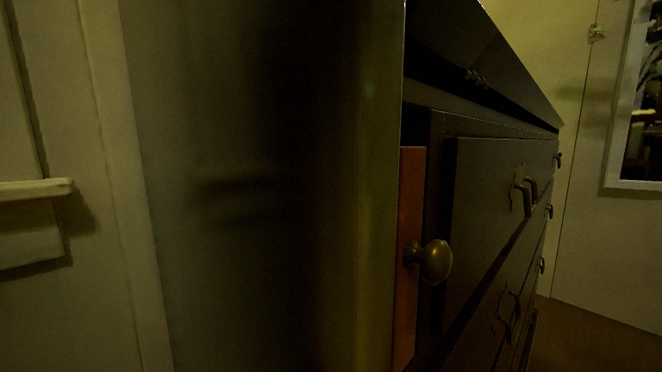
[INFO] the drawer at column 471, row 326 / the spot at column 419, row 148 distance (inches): 6
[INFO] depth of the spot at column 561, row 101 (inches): 40
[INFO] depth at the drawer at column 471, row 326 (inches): 6
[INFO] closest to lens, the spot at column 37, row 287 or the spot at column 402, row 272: spot at column 402, row 272
